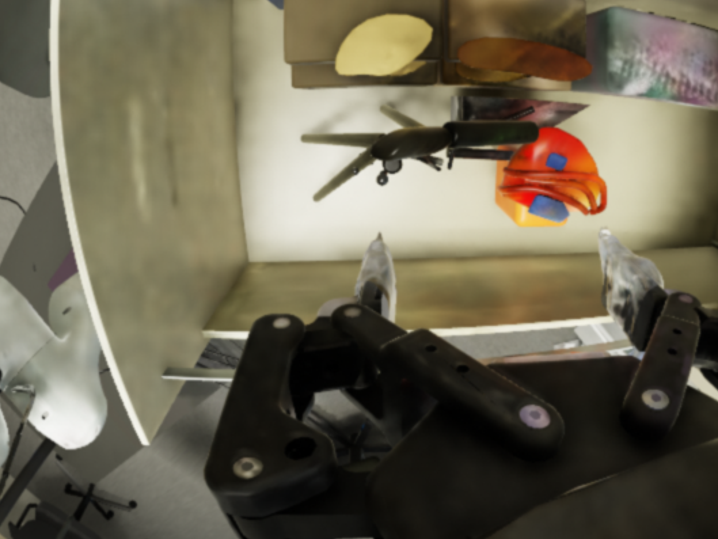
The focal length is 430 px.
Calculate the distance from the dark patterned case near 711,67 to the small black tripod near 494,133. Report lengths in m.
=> 0.28
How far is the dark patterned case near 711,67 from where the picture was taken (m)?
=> 0.28
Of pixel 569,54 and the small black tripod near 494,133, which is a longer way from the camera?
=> pixel 569,54
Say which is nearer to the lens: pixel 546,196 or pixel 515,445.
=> pixel 515,445
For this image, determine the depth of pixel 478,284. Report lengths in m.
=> 0.42
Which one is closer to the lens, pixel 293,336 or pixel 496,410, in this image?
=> pixel 496,410
